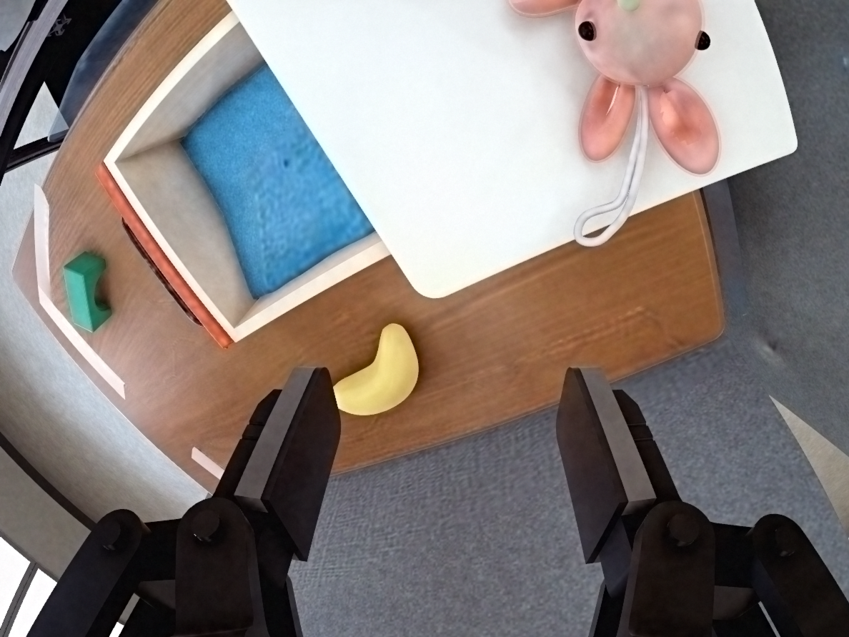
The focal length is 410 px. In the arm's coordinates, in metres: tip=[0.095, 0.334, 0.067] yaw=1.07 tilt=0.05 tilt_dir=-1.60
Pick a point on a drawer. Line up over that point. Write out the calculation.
Drawer: at (188, 231)
Spot straight below the gripper: (459, 284)
Offset right in the picture ≈ -0.131 m
Offset up in the picture ≈ 0.014 m
Picture right, in the arm's axes = (cos(yaw), sin(yaw)) = (cos(1.07), sin(1.07)) = (0.480, 0.877)
Picture up, in the arm's axes = (-sin(yaw), cos(yaw)) = (-0.877, 0.480)
Move = offset right × picture right + offset up × picture up = -0.131 × (0.480, 0.877) + 0.014 × (-0.877, 0.480) = (-0.075, -0.108) m
Target = tip + move = (0.095, 0.334) + (-0.075, -0.108) = (0.020, 0.226) m
Distance to move = √((-0.075)² + (-0.108)²) = 0.131 m
Lined up to begin with (within 0.02 m)? 0.131 ≥ 0.02, so no
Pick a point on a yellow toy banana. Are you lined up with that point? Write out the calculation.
Yellow toy banana: at (395, 364)
Spot straight below the gripper: (459, 284)
Offset right in the picture ≈ -0.044 m
Offset up in the picture ≈ -0.098 m
Picture right, in the arm's axes = (cos(yaw), sin(yaw)) = (cos(1.07), sin(1.07)) = (0.480, 0.877)
Picture up, in the arm's axes = (-sin(yaw), cos(yaw)) = (-0.877, 0.480)
Move = offset right × picture right + offset up × picture up = -0.044 × (0.480, 0.877) + (-0.098) × (-0.877, 0.480) = (0.065, -0.086) m
Target = tip + move = (0.095, 0.334) + (0.065, -0.086) = (0.160, 0.248) m
Distance to move = √(0.065² + (-0.086)²) = 0.108 m
Lined up (within 0.02 m)? 0.108 ≥ 0.02, so no
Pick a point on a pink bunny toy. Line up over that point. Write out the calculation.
Pink bunny toy: at (656, 43)
Spot straight below the gripper: (459, 284)
Offset right in the picture ≈ 0.041 m
Offset up in the picture ≈ 0.079 m
Picture right, in the arm's axes = (cos(yaw), sin(yaw)) = (cos(1.07), sin(1.07)) = (0.480, 0.877)
Picture up, in the arm's axes = (-sin(yaw), cos(yaw)) = (-0.877, 0.480)
Move = offset right × picture right + offset up × picture up = 0.041 × (0.480, 0.877) + 0.079 × (-0.877, 0.480) = (-0.050, 0.074) m
Target = tip + move = (0.095, 0.334) + (-0.050, 0.074) = (0.045, 0.408) m
Distance to move = √((-0.050)² + 0.074²) = 0.089 m
Lined up to begin with (within 0.02 m)? 0.089 ≥ 0.02, so no
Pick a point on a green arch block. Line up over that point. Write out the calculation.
Green arch block: at (84, 272)
Spot straight below the gripper: (459, 284)
Offset right in the picture ≈ -0.298 m
Offset up in the picture ≈ -0.020 m, ignoring height (the point only appears above the landing spot because of the viewpoint)
Picture right, in the arm's axes = (cos(yaw), sin(yaw)) = (cos(1.07), sin(1.07)) = (0.480, 0.877)
Picture up, in the arm's axes = (-sin(yaw), cos(yaw)) = (-0.877, 0.480)
Move = offset right × picture right + offset up × picture up = -0.298 × (0.480, 0.877) + (-0.020) × (-0.877, 0.480) = (-0.126, -0.271) m
Target = tip + move = (0.095, 0.334) + (-0.126, -0.271) = (-0.031, 0.063) m
Distance to move = √((-0.126)² + (-0.271)²) = 0.299 m
Lined up to begin with (within 0.02 m)? 0.299 ≥ 0.02, so no
